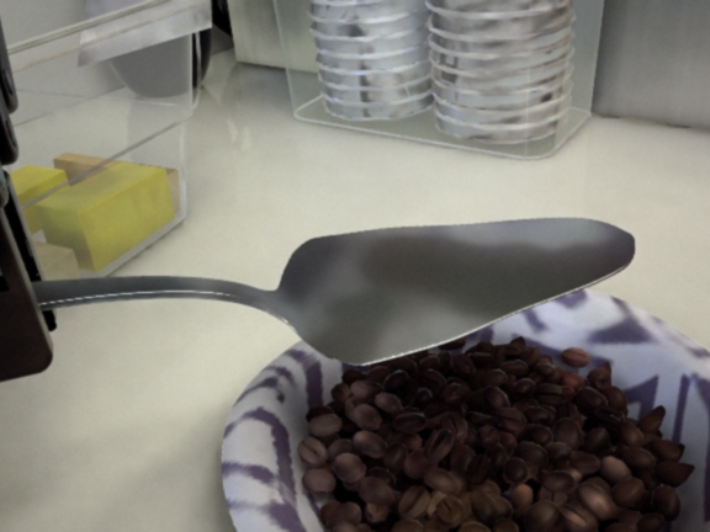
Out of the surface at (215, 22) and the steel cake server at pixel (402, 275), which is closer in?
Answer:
The steel cake server at pixel (402, 275)
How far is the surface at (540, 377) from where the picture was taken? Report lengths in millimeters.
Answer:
~233 mm
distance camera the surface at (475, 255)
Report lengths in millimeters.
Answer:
~191 mm
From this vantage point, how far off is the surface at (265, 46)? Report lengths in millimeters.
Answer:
~618 mm
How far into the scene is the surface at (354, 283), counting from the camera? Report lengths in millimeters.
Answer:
~182 mm
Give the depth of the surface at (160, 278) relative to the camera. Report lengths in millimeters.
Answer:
~159 mm
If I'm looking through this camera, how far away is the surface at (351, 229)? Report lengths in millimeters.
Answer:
~358 mm
